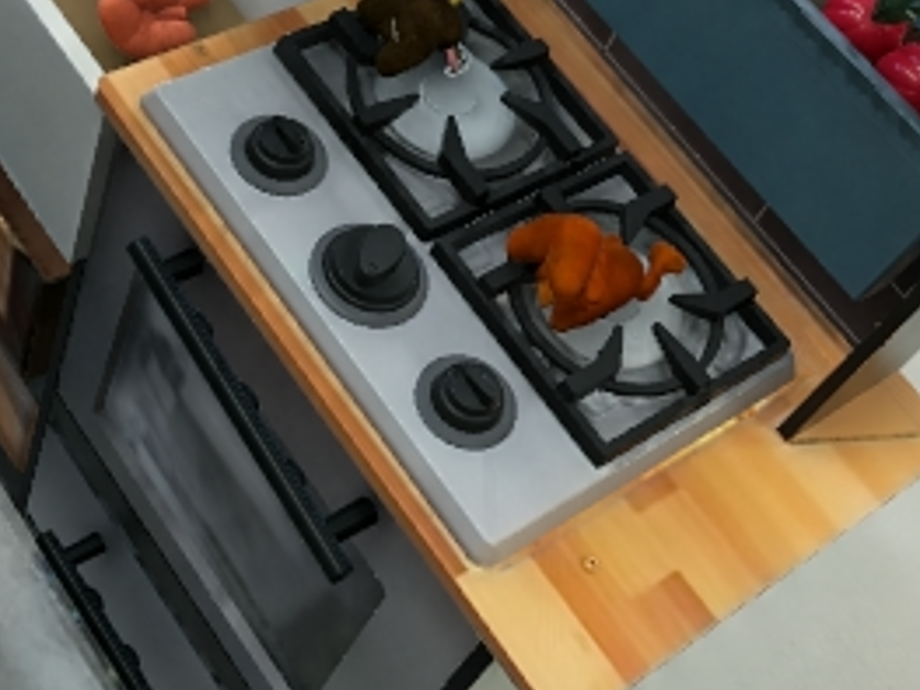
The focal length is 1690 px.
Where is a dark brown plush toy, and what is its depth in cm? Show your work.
Pixel: (432, 22)
Edges: (371, 34), (464, 29)
Size in pixels = √((464 - 371)² + (34 - 29)²) = 93 px
Physical size ≈ 5.0 cm
Depth = focal length · physical size / size in pixels = 1690 · 5.0 / 93 = 90.9 cm
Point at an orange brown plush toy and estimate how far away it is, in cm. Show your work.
Pixel: (561, 239)
Edges: (577, 213), (618, 309)
Size in pixels = √((618 - 577)² + (309 - 213)²) = 104 px
Physical size ≈ 5.2 cm
Depth = focal length · physical size / size in pixels = 1690 · 5.2 / 104 = 84.5 cm
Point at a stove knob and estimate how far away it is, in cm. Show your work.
Pixel: (274, 152)
Edges: (244, 148), (313, 148)
Size in pixels = 313 - 244 = 69 px
Physical size ≈ 3.4 cm
Depth = focal length · physical size / size in pixels = 1690 · 3.4 / 69 = 83.3 cm
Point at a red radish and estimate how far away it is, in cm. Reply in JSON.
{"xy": [879, 12], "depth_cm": 77.9}
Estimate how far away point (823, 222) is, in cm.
84.5
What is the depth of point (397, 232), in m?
0.820
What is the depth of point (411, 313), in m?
0.816
